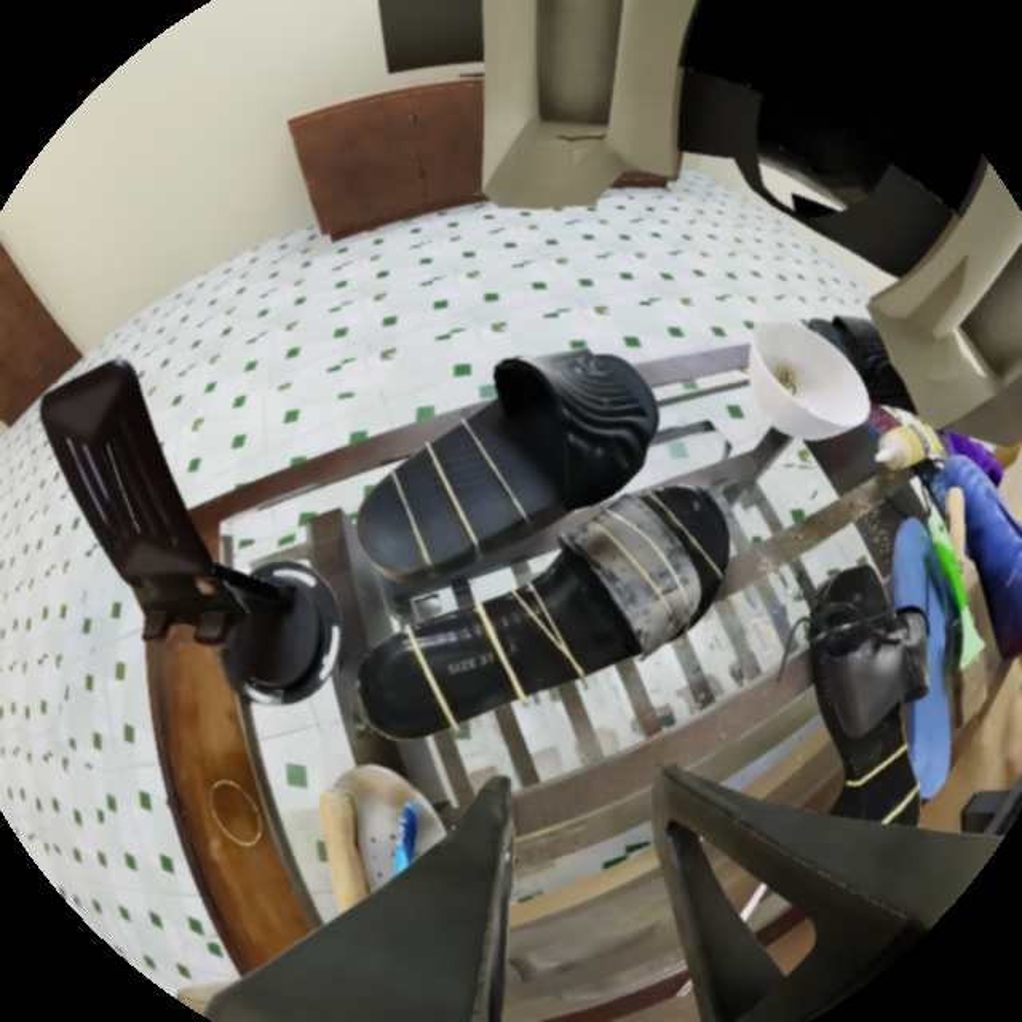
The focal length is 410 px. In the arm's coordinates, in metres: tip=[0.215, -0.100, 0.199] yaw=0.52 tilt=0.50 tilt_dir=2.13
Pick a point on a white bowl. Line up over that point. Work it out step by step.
White bowl: pixel (823, 409)
Where the gripper would land: (545, 737)
Offset right in the image ≈ 0.262 m
Offset up in the image ≈ 0.230 m
Image right, in the arm's axes = (cos(yaw), sin(yaw)) = (cos(0.52), sin(0.52)) = (0.868, 0.497)
Image up, in the arm's axes = (-sin(yaw), cos(yaw)) = (-0.497, 0.868)
Move = offset right × image right + offset up × image up = 0.262 × (0.868, 0.497) + 0.230 × (-0.497, 0.868) = (0.113, 0.330) m
Target = tip + move = (0.215, -0.100) + (0.113, 0.330) = (0.328, 0.230) m
Length of the move = √(0.113² + 0.330²) = 0.349 m
Lined up already (within 0.02 m)? 0.349 ≥ 0.02, so no
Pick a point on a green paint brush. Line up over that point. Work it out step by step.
Green paint brush: pixel (955, 609)
Where the gripper would land: (545, 737)
Offset right in the image ≈ 0.369 m
Offset up in the image ≈ 0.033 m
Image right, in the arm's axes = (cos(yaw), sin(yaw)) = (cos(0.52), sin(0.52)) = (0.868, 0.497)
Image up, in the arm's axes = (-sin(yaw), cos(yaw)) = (-0.497, 0.868)
Move = offset right × image right + offset up × image up = 0.369 × (0.868, 0.497) + 0.033 × (-0.497, 0.868) = (0.304, 0.212) m
Target = tip + move = (0.215, -0.100) + (0.304, 0.212) = (0.519, 0.112) m
Length of the move = √(0.304² + 0.212²) = 0.371 m
Lined up already (within 0.02 m)? 0.371 ≥ 0.02, so no
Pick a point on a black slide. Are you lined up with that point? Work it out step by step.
Black slide: pixel (535, 479)
Where the gripper would land: (545, 737)
Offset right in the image ≈ -0.003 m
Offset up in the image ≈ 0.147 m
Image right, in the arm's axes = (cos(yaw), sin(yaw)) = (cos(0.52), sin(0.52)) = (0.868, 0.497)
Image up, in the arm's axes = (-sin(yaw), cos(yaw)) = (-0.497, 0.868)
Move = offset right × image right + offset up × image up = -0.003 × (0.868, 0.497) + 0.147 × (-0.497, 0.868) = (-0.076, 0.126) m
Target = tip + move = (0.215, -0.100) + (-0.076, 0.126) = (0.139, 0.026) m
Length of the move = √((-0.076)² + 0.126²) = 0.147 m
Lined up (within 0.02 m)? 0.147 ≥ 0.02, so no
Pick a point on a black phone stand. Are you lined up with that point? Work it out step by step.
Black phone stand: pixel (281, 652)
Where the gripper would land: (545, 737)
Offset right in the image ≈ -0.158 m
Offset up in the image ≈ 0.041 m
Image right, in the arm's axes = (cos(yaw), sin(yaw)) = (cos(0.52), sin(0.52)) = (0.868, 0.497)
Image up, in the arm's axes = (-sin(yaw), cos(yaw)) = (-0.497, 0.868)
Move = offset right × image right + offset up × image up = -0.158 × (0.868, 0.497) + 0.041 × (-0.497, 0.868) = (-0.158, -0.043) m
Target = tip + move = (0.215, -0.100) + (-0.158, -0.043) = (0.057, -0.143) m
Length of the move = √((-0.158)² + (-0.043)²) = 0.164 m
Lined up (within 0.02 m)? 0.164 ≥ 0.02, so no
